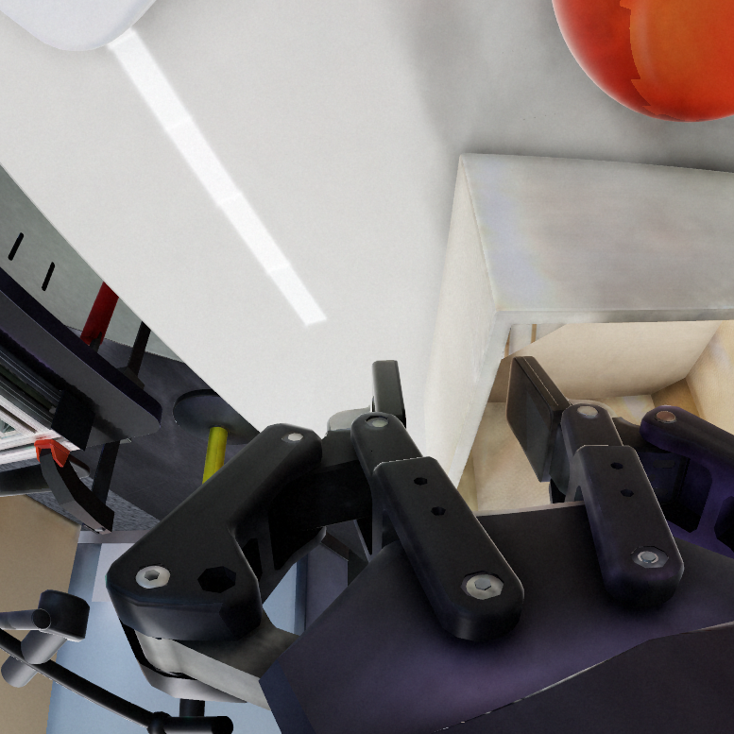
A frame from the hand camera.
1. Distance of the spot at pixel (367, 114) from camera < 11 centimetres? (Y/N)
N
2. Distance of the spot at pixel (584, 293) from camera < 5 centimetres? (Y/N)
N
3. Distance of the spot at pixel (389, 325) from camera < 52 centimetres? (Y/N)
Y
4. Distance of the spot at pixel (174, 154) from camera < 7 centimetres? (Y/N)
N
5. Distance of the spot at pixel (487, 188) from camera < 20 centimetres? (Y/N)
Y
6. Distance of the spot at pixel (71, 33) from camera < 7 centimetres? (Y/N)
N
